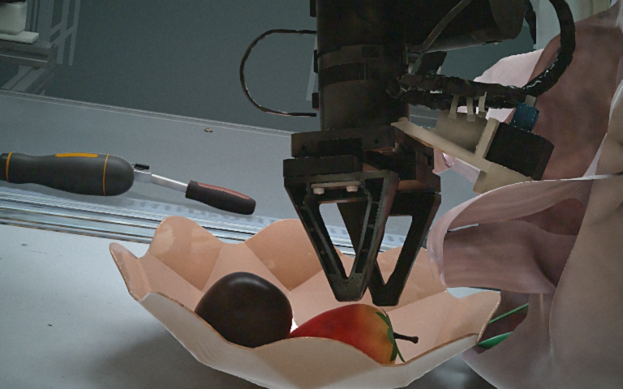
Point x=341, y=203 sits 859 millimeters from the camera.
distance from point x=74, y=363 to point x=520, y=267 is roughly 278 millimeters
The distance between the lens and point x=520, y=267 is 742 millimeters.
